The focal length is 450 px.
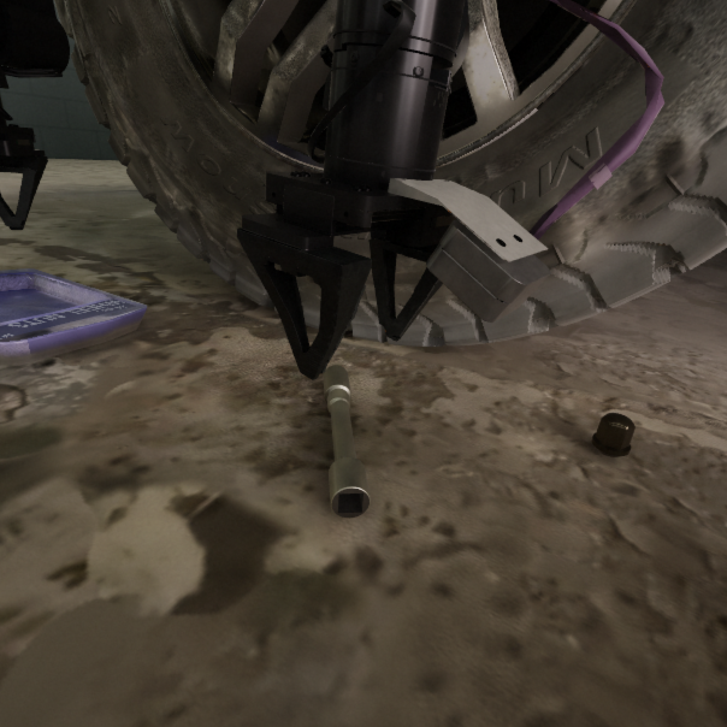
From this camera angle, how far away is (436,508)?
0.259m

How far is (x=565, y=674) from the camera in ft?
0.586

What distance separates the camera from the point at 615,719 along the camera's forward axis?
0.542 feet

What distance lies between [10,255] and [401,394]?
69.8 centimetres

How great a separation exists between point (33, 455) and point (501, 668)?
282 mm

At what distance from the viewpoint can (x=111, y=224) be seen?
3.356 feet

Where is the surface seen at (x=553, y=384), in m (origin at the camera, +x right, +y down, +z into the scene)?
(0.175, 0.019, 0.415)

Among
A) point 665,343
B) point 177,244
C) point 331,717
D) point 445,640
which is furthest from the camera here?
point 177,244

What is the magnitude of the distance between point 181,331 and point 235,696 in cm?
37.4

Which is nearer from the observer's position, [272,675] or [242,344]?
[272,675]

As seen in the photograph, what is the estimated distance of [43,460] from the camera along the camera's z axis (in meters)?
0.277

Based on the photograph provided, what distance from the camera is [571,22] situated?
1.351 ft

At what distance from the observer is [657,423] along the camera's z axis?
0.362 m

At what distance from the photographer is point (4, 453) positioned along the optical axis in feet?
0.923

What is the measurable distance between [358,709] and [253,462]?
0.153 metres

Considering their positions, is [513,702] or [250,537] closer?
[513,702]

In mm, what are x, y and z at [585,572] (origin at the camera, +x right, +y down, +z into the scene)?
(110, 103, 224)

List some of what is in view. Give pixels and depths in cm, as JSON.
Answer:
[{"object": "blue-purple tray", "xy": [72, 321], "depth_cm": 41.3}, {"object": "silver socket extension bar", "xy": [353, 471], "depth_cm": 25.0}, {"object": "dark lug nut", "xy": [615, 437], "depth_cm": 30.7}]
